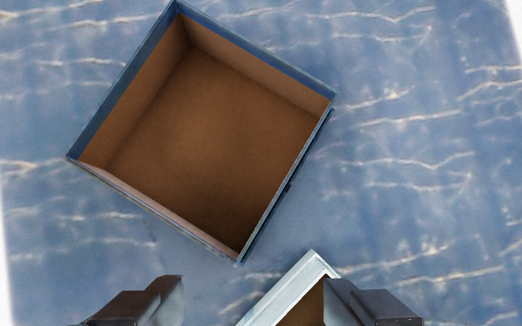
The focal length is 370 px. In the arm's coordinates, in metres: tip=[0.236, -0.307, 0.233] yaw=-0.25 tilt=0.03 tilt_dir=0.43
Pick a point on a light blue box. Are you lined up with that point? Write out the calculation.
Light blue box: pixel (279, 288)
Going straight down, the gripper lands at: (251, 251)
Gap right in the picture ≈ 0.023 m
Gap up in the picture ≈ -0.029 m
Picture right, in the arm's axes = (cos(yaw), sin(yaw)) = (cos(-0.25), sin(-0.25)) = (0.969, -0.247)
Picture up, in the arm's axes = (-sin(yaw), cos(yaw)) = (0.247, 0.969)
Move = gap right × picture right + gap up × picture up = 0.023 × (0.969, -0.247) + (-0.029) × (0.247, 0.969) = (0.015, -0.034) m
New position = tip + move = (0.236, -0.307) + (0.015, -0.034) = (0.251, -0.341) m
Distance to move = √(0.015² + (-0.034)²) = 0.037 m
Lined up (within 0.02 m)? 0.037 ≥ 0.02, so no
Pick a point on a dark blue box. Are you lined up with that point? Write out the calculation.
Dark blue box: pixel (185, 144)
Going straight down, the gripper lands at: (251, 251)
Gap right in the picture ≈ -0.059 m
Gap up in the picture ≈ 0.090 m
Picture right, in the arm's axes = (cos(yaw), sin(yaw)) = (cos(-0.25), sin(-0.25)) = (0.969, -0.247)
Picture up, in the arm's axes = (-sin(yaw), cos(yaw)) = (0.247, 0.969)
Move = gap right × picture right + gap up × picture up = -0.059 × (0.969, -0.247) + 0.090 × (0.247, 0.969) = (-0.035, 0.102) m
New position = tip + move = (0.236, -0.307) + (-0.035, 0.102) = (0.201, -0.205) m
Distance to move = √((-0.035)² + 0.102²) = 0.108 m
Lined up (within 0.02 m)? 0.108 ≥ 0.02, so no
